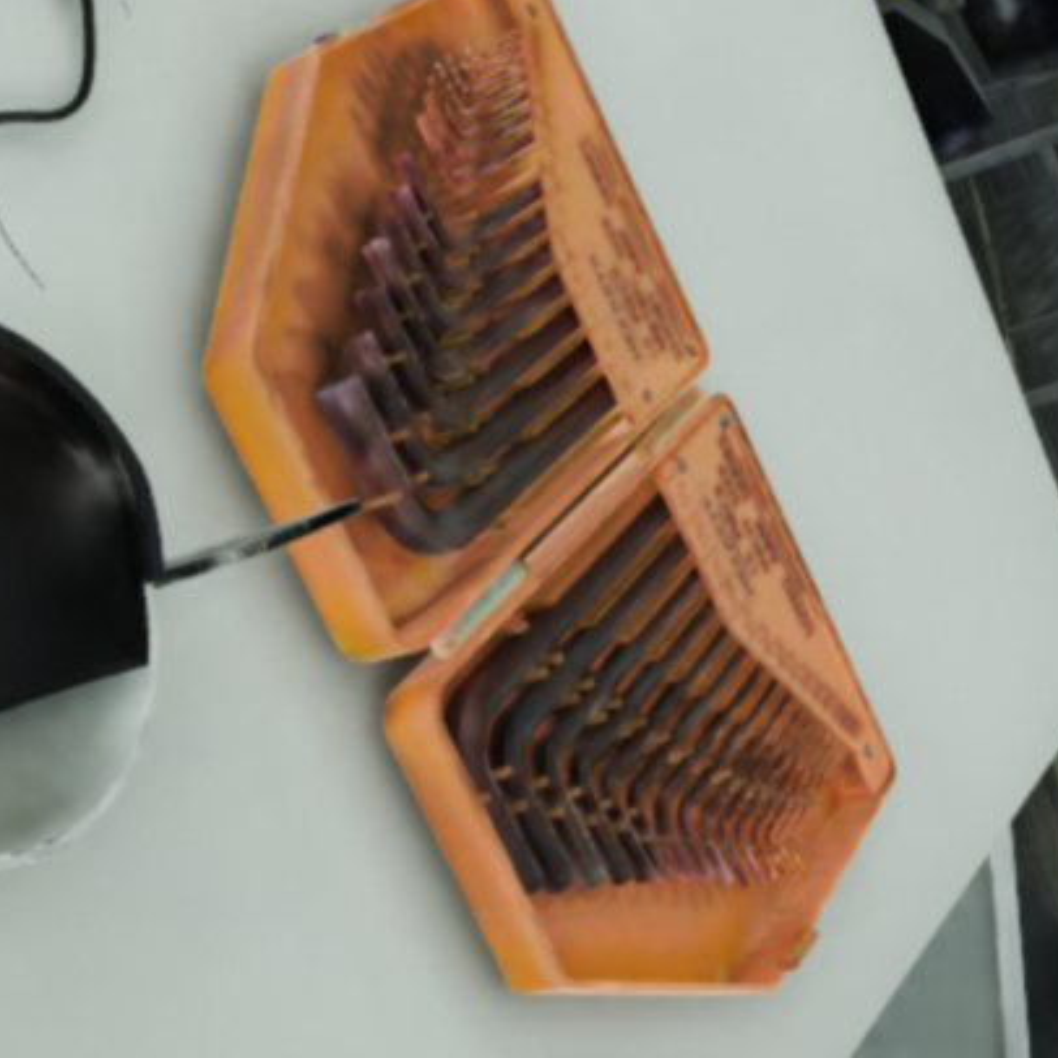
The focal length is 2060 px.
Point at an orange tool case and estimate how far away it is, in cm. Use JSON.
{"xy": [486, 347], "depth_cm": 51.3}
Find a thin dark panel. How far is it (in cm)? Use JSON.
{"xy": [298, 525], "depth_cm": 37.5}
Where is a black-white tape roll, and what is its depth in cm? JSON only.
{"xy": [42, 665], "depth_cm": 34.9}
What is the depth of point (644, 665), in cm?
53.9
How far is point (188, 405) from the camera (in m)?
0.444
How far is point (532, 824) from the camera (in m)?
0.479
